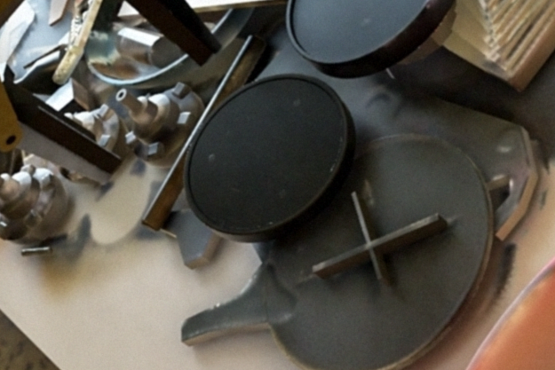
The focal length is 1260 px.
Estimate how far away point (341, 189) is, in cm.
48.5
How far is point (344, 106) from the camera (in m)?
0.49
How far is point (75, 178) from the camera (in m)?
0.59
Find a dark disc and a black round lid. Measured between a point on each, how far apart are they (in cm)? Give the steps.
Dark disc: pixel (384, 239), depth ≈ 45.0 cm
Black round lid: pixel (367, 11), depth ≈ 48.6 cm
Offset across the image ≈ 8.4 cm
Depth offset = 48.6 − 45.0 = 3.6 cm
Distance = √(offset across the image² + depth offset²) = √(8.4² + 3.6²) = 9.1 cm
